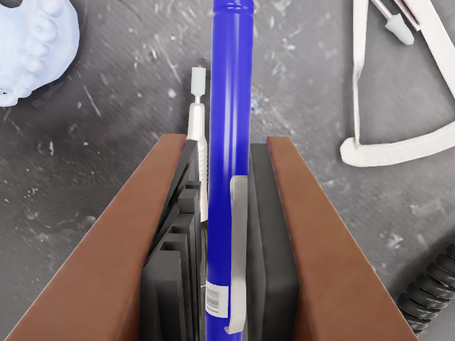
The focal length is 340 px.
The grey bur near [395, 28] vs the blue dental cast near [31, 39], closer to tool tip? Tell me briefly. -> The closer one is the grey bur.
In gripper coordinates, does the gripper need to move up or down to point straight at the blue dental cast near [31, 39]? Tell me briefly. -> The gripper should go up.
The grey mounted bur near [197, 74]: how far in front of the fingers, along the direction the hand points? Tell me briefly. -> About 10.1 centimetres along the axis.
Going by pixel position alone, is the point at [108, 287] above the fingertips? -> No.
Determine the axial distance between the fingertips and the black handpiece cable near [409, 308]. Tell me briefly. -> 6.3 centimetres from the fingertips.
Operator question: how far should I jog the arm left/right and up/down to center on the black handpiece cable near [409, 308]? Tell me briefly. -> I'd say 8.9 centimetres right and 9.9 centimetres down.
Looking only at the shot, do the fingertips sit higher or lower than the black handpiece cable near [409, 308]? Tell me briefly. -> In the shot, the fingertips appear higher than the black handpiece cable near [409, 308].
